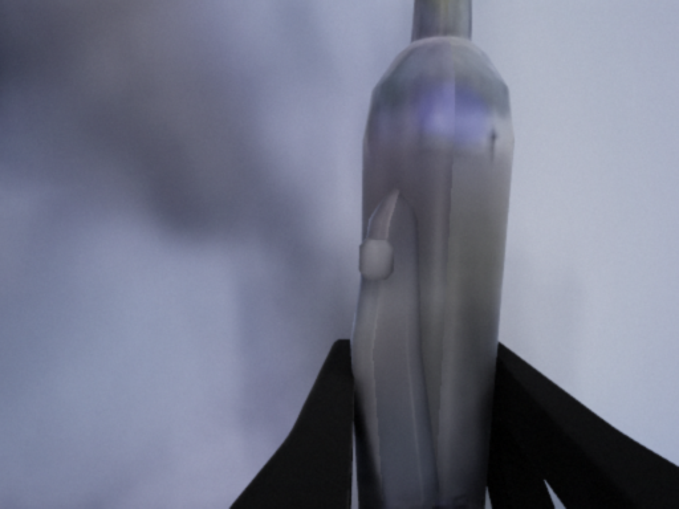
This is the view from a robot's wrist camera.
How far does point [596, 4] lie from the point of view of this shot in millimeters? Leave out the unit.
138
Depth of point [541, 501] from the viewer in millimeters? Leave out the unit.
78
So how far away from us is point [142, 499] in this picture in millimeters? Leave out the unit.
161
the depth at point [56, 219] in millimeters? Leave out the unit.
148
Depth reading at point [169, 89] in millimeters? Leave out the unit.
142
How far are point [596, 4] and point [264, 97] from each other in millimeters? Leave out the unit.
99
